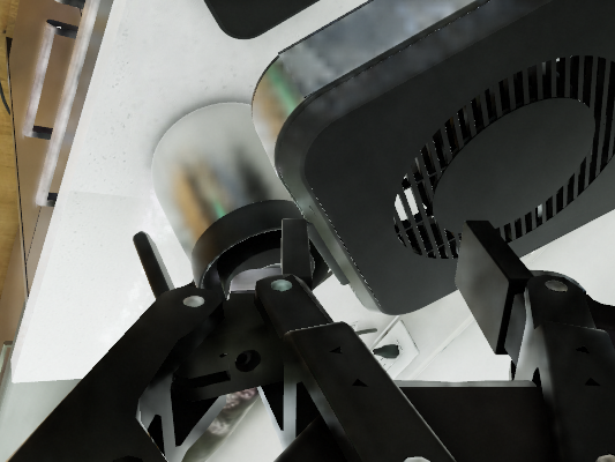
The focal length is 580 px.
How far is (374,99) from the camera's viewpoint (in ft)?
0.64

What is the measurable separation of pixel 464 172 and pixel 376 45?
0.237 feet

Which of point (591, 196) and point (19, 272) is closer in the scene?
point (591, 196)

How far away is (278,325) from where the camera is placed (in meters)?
0.11

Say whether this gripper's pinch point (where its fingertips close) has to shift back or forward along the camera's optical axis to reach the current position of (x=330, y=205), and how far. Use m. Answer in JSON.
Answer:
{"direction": "forward", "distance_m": 0.054}

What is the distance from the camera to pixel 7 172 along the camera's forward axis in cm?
162.8

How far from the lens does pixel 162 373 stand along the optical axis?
0.321ft

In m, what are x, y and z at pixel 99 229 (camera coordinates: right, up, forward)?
(-0.238, 0.002, 0.659)

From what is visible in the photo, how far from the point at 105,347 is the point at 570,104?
74.9cm

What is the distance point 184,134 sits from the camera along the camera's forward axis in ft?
1.84

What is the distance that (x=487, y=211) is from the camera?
26.9 cm

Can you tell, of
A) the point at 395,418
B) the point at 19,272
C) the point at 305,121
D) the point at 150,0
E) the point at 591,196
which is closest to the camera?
the point at 395,418

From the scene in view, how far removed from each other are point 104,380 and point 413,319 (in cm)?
99.9

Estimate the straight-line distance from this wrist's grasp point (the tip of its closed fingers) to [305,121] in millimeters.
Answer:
53

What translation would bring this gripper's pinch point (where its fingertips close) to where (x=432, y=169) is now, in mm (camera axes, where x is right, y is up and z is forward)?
(29, 30, 62)

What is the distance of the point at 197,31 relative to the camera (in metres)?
0.53

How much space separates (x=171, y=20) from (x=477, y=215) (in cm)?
36.0

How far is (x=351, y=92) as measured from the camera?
0.19 meters

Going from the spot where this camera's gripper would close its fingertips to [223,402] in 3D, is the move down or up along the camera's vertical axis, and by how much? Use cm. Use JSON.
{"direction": "down", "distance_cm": 3.3}

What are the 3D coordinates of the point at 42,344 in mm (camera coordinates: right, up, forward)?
(-357, -153, 773)

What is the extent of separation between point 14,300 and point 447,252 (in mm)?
1728

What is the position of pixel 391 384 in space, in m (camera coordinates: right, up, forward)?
(0.013, -0.024, 0.089)

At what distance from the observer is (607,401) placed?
0.286ft

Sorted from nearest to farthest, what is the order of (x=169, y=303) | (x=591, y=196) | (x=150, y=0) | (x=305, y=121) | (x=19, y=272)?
(x=169, y=303)
(x=305, y=121)
(x=591, y=196)
(x=150, y=0)
(x=19, y=272)

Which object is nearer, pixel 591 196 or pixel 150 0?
pixel 591 196

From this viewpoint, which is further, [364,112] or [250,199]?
[250,199]

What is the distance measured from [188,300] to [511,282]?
74 mm
